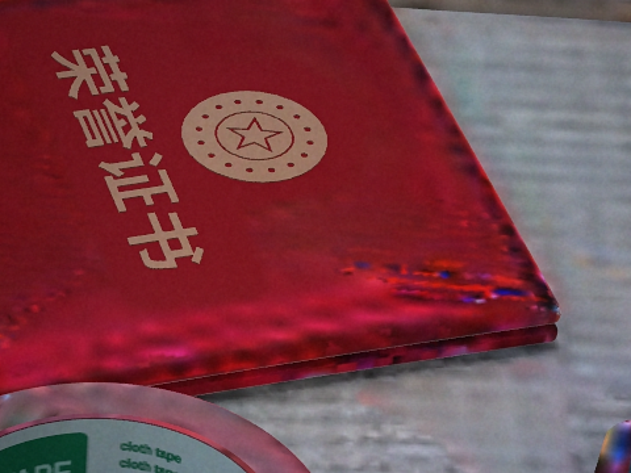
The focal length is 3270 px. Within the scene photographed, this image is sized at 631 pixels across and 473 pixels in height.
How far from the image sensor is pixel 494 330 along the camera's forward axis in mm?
811

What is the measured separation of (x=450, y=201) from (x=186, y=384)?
0.306 feet

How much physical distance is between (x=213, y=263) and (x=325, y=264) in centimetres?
2.8

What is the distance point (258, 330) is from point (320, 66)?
0.356 feet

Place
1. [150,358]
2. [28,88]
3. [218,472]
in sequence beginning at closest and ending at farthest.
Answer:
[218,472] → [150,358] → [28,88]

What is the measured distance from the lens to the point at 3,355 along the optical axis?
2.564 ft

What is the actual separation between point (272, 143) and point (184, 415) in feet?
0.477

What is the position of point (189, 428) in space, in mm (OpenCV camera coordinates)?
(-28, 42, 716)

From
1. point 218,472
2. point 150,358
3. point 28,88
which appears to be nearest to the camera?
point 218,472

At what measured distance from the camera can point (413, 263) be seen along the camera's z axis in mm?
819

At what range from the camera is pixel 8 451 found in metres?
0.714

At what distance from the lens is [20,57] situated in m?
0.870

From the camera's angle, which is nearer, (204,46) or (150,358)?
(150,358)

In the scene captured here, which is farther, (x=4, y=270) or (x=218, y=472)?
(x=4, y=270)

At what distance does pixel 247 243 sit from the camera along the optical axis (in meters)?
0.818

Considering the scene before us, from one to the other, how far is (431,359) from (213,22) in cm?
13.1

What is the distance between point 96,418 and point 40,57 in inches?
7.06

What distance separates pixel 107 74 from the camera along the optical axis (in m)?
0.867

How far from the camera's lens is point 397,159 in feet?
2.790

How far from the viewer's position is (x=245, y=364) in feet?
2.597

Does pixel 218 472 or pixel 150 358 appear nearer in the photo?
pixel 218 472

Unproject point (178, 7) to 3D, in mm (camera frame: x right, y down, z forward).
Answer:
(-38, -63, 895)

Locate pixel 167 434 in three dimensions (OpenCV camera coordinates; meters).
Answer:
(-0.032, 0.043, 0.717)
